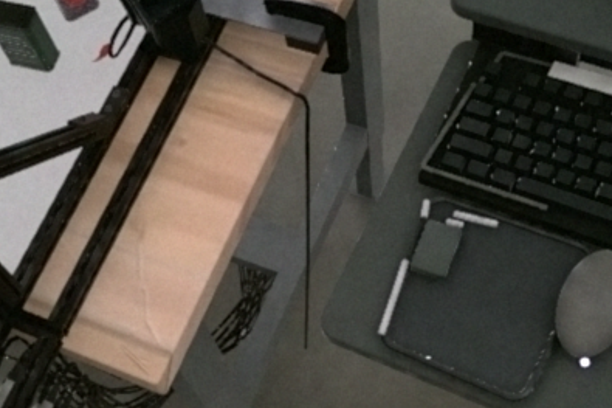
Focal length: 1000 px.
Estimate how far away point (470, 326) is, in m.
0.870
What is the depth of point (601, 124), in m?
0.894
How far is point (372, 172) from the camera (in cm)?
186.0
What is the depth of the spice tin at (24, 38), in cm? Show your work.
Real span ≈ 9.5 cm
Opposite edges: (0, 0), (46, 72)
Span in pixels = √((46 − 0)² + (72 − 0)²) = 85 px
Depth = focal length × real span ÷ span in pixels = 1000 × 9.5 ÷ 85 = 111.8 cm
